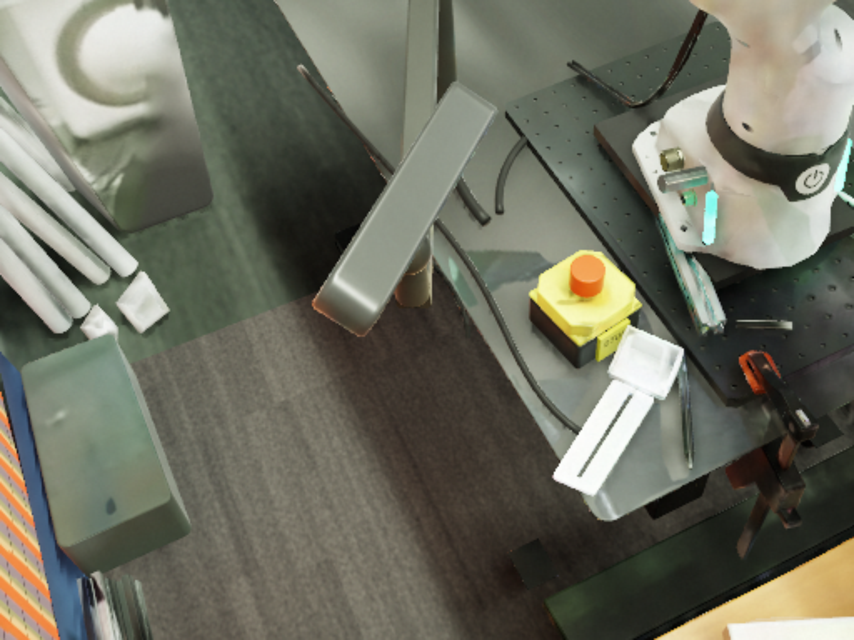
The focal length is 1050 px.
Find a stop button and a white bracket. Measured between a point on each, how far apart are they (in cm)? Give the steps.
Stop button: pixel (596, 315), depth ≈ 97.0 cm
White bracket: pixel (646, 359), depth ≈ 100.3 cm
Gap in the image plane ≈ 6.8 cm
Depth gap = 100.3 - 97.0 = 3.3 cm
Distance = √(gap in the image plane² + depth gap²) = √(6.8² + 3.3²) = 7.6 cm
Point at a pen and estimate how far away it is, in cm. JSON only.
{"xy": [689, 434], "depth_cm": 95.3}
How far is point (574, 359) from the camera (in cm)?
100.0
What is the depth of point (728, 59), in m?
1.23
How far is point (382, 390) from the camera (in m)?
1.86
